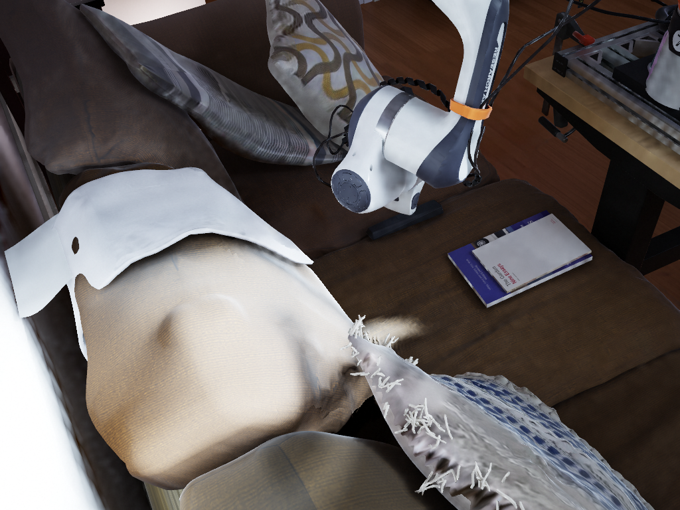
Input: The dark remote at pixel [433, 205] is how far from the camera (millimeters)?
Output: around 1419 millimetres
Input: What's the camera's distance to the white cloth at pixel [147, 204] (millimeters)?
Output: around 924 millimetres
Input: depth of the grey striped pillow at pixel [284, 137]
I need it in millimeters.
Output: around 1474 millimetres
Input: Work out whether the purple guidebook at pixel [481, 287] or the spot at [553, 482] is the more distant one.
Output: the purple guidebook at pixel [481, 287]
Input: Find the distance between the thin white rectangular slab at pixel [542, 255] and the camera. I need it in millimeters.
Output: around 1244 millimetres
